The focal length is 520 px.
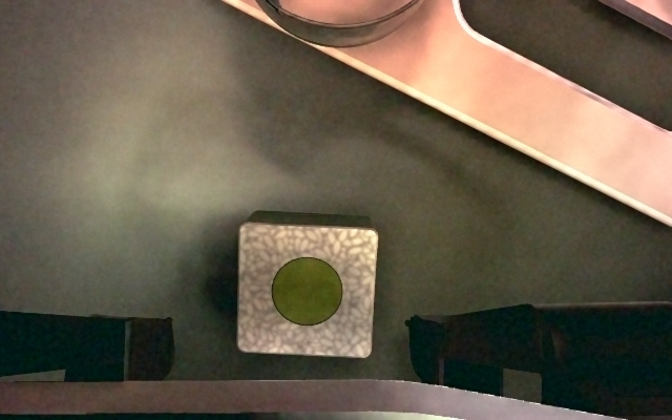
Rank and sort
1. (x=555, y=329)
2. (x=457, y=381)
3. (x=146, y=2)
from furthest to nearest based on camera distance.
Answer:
(x=146, y=2)
(x=457, y=381)
(x=555, y=329)

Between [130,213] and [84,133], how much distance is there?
0.027m

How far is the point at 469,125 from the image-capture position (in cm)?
15.0

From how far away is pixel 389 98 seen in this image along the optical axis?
0.503ft

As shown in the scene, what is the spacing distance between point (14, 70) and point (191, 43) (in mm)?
53

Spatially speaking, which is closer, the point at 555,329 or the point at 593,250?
the point at 555,329

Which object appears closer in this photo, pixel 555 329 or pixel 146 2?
pixel 555 329

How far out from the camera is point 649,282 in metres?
0.163

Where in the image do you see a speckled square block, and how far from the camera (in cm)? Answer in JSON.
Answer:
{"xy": [328, 256], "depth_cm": 14.0}

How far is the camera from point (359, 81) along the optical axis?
153 millimetres

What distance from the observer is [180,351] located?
6.60 inches

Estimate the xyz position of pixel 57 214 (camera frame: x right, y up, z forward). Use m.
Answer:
(-0.085, -0.001, 0.160)

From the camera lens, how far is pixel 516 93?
0.483 feet

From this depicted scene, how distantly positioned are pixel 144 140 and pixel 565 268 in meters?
0.135

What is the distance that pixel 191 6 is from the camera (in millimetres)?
149

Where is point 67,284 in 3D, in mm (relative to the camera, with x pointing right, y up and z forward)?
(-84, -23, 164)

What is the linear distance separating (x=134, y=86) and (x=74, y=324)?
0.268 ft

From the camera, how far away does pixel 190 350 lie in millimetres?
168
